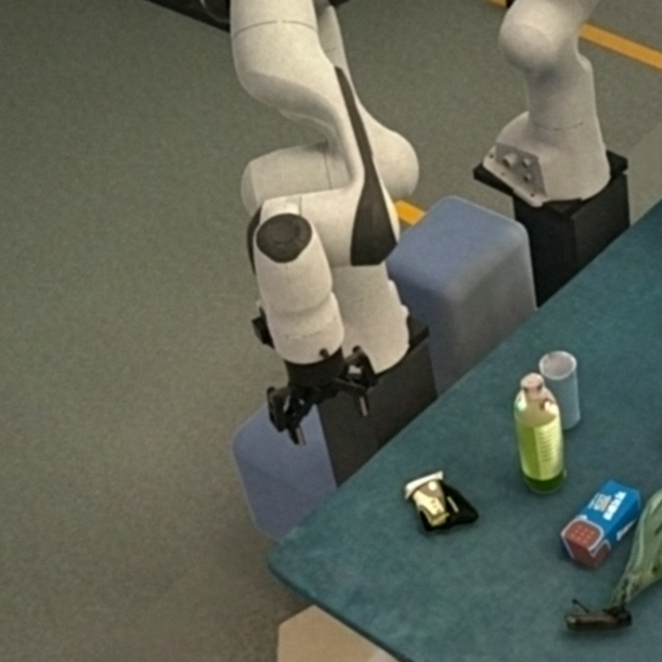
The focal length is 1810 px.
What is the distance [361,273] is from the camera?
2.692m

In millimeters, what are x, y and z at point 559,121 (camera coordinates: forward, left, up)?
(2932, -369, 338)

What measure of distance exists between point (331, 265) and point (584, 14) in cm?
80.9

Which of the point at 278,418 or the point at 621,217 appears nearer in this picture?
the point at 278,418

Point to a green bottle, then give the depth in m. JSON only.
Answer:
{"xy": [532, 432], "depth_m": 2.497}

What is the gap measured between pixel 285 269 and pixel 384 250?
15.2 cm

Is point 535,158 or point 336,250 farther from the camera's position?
point 535,158

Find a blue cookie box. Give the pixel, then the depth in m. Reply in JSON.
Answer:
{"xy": [592, 536], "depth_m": 2.466}

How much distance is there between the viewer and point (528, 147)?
3008mm

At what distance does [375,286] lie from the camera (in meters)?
2.725

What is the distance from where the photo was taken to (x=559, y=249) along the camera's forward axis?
10.160 feet

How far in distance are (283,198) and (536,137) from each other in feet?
2.762

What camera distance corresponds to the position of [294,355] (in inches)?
88.04

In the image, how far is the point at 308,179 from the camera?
2581 millimetres

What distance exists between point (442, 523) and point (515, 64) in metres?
0.733

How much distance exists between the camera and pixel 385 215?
7.289 feet

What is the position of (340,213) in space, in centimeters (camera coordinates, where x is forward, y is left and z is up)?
(221.9, -1.2, 14.2)

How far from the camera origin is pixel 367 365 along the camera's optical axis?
2.331 metres

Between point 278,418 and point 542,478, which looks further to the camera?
point 542,478
